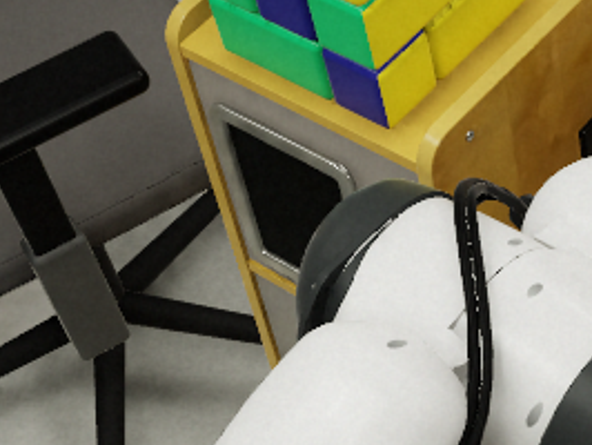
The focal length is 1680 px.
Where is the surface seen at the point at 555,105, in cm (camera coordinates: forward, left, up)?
(126.3, -19.5, 8.8)

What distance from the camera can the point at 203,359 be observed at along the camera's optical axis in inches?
95.48

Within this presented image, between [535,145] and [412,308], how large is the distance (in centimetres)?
49.6

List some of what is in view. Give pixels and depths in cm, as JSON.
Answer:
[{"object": "chair", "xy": [52, 134], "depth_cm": 168.9}]

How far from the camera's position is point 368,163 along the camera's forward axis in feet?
4.051

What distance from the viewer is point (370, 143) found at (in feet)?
3.965

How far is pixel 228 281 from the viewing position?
2.515 meters

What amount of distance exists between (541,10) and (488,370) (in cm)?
55.7

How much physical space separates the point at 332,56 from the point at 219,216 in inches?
56.30

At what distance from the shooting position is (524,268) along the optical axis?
0.799 meters

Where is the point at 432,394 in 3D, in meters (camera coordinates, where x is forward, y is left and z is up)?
(0.732, -0.060, -0.075)

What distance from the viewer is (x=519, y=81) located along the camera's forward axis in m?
1.211

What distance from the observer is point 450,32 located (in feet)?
3.959

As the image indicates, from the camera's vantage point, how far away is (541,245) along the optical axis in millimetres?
830
